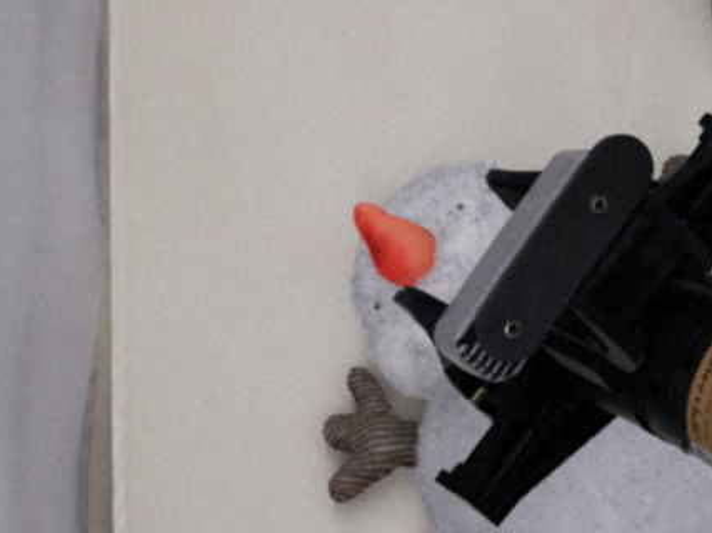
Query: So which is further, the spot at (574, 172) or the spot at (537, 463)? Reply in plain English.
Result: That would be the spot at (537, 463).
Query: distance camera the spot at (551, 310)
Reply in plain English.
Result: Close to 493 millimetres.
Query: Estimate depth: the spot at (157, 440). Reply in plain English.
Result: It's roughly 743 millimetres from the lens.
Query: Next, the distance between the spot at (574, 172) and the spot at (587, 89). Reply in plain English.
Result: Just about 279 millimetres.
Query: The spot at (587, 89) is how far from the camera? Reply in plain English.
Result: I'd say 766 millimetres.
